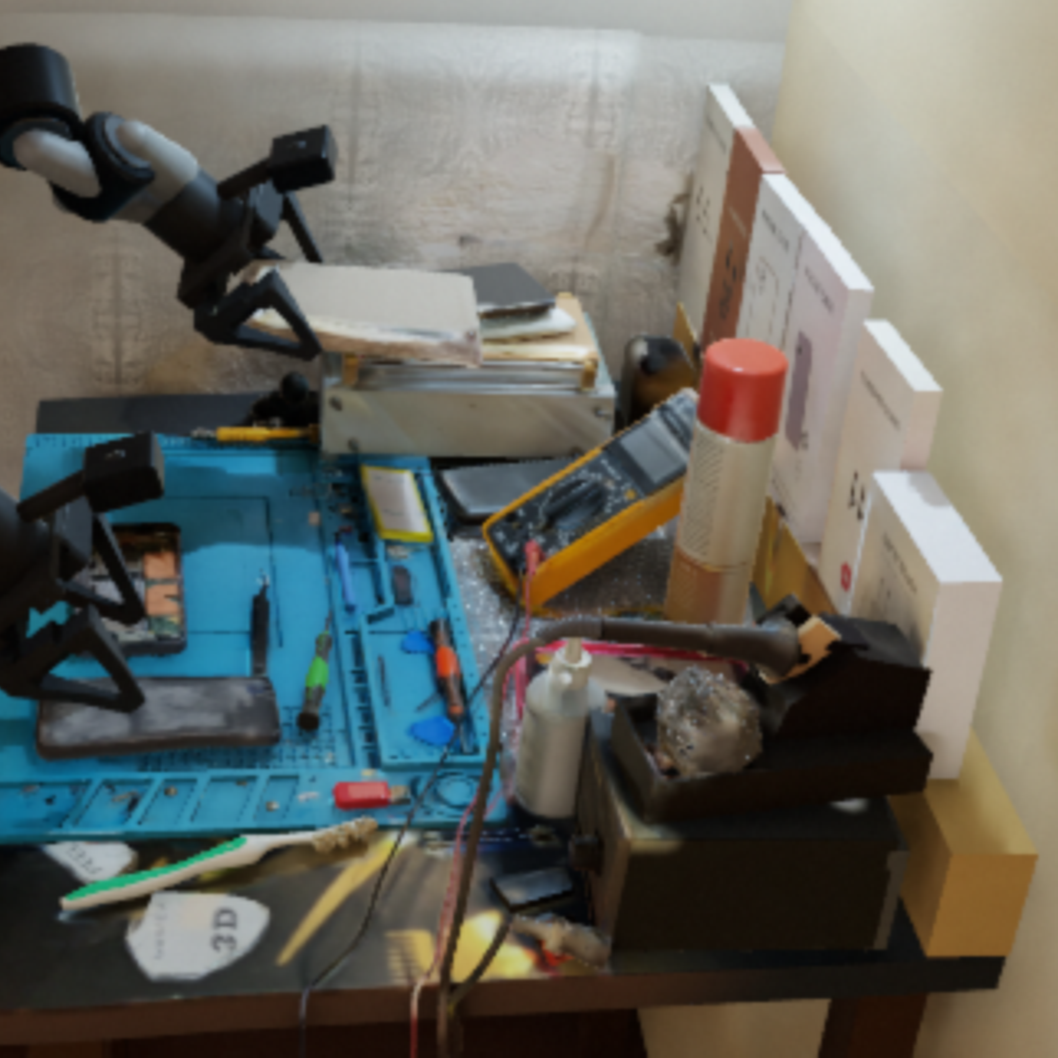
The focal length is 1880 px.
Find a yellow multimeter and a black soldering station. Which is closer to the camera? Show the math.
Yellow multimeter: pixel (586, 504), depth ≈ 129.2 cm
Black soldering station: pixel (662, 898), depth ≈ 97.3 cm
Comparison: 97.3 < 129.2
Closer: black soldering station
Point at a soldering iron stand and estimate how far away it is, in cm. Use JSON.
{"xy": [875, 747], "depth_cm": 99.4}
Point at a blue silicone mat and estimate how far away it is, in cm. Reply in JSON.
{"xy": [241, 533], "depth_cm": 134.3}
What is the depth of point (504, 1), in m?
1.460
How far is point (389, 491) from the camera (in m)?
1.380
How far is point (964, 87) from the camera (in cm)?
111.6
